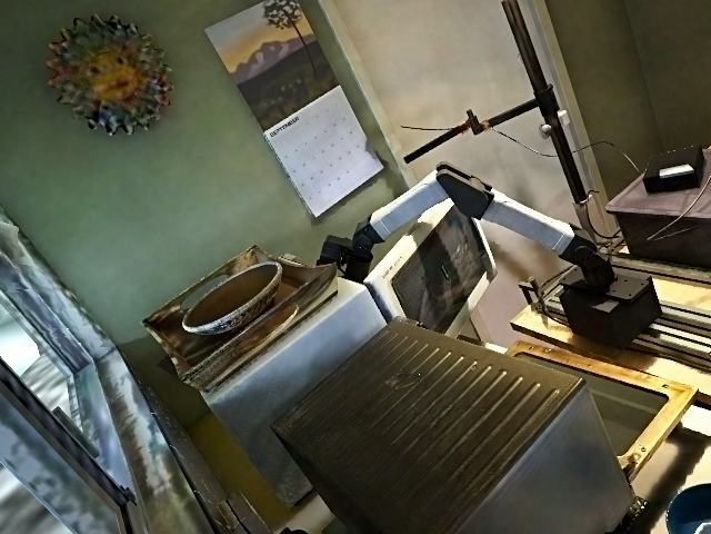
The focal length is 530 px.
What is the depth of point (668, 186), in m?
1.31
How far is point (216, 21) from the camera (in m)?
1.47
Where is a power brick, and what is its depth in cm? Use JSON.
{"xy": [690, 168], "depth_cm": 125.7}
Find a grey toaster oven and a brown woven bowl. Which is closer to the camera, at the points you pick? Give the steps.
Grey toaster oven: at (549, 447), depth ≈ 61.9 cm
Brown woven bowl: at (211, 315), depth ≈ 124.5 cm
Compare the depths: 61.9 < 124.5
Answer: grey toaster oven
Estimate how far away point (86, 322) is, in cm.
137.9
